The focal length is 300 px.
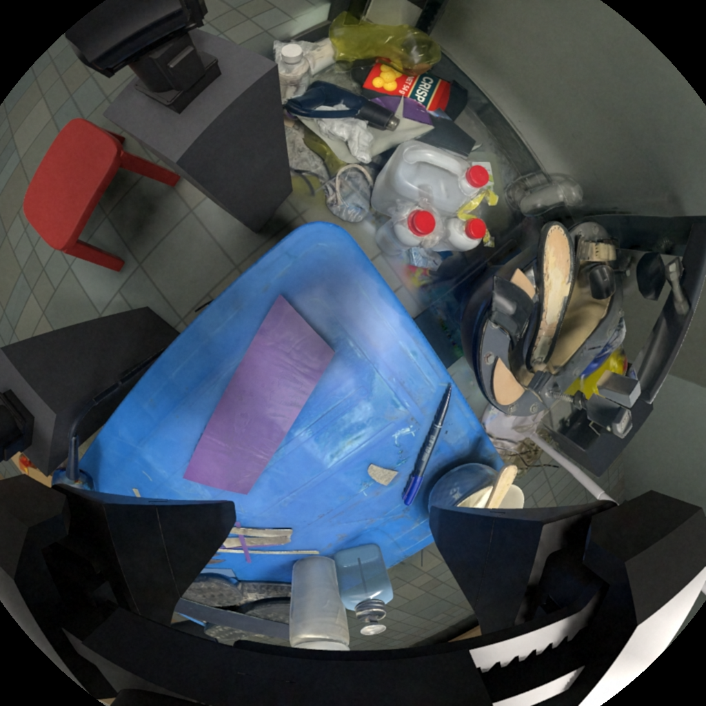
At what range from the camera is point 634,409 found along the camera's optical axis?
0.729 m

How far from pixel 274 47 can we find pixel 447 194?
0.503 metres

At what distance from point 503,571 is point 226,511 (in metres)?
0.105

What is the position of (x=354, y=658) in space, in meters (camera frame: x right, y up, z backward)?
(0.000, -0.048, -0.029)

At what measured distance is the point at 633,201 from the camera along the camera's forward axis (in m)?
0.424

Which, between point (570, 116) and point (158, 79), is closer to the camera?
point (158, 79)

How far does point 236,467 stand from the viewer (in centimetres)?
27.3

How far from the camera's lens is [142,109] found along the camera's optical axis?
6.71 inches

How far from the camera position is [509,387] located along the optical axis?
0.420 m

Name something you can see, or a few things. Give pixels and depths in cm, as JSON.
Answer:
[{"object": "worn loose sole", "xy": [552, 252], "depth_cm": 36.0}, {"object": "red chips bag", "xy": [387, 81], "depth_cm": 50.9}, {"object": "clear bottle", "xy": [372, 577], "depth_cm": 27.3}, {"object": "blue marker pen", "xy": [438, 424], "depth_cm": 28.6}, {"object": "low red stool", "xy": [70, 181], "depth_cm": 33.7}]

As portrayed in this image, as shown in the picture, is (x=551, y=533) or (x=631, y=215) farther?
(x=631, y=215)

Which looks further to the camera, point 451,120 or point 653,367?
point 451,120

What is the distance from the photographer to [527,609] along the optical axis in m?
0.045

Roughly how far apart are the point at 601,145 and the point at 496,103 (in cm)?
31.6

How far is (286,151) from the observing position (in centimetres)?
40.6

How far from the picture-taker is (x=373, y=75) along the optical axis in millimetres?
504

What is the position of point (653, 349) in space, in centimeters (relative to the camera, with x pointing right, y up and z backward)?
(35.4, 0.4, -22.2)

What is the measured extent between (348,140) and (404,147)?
0.561ft
